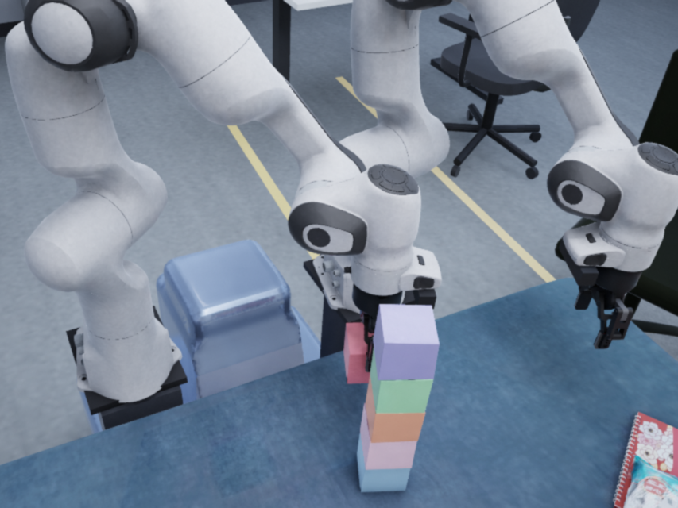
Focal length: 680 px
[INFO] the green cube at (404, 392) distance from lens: 35.5 in
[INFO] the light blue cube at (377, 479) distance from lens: 40.9 in
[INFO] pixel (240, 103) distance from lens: 31.8 in
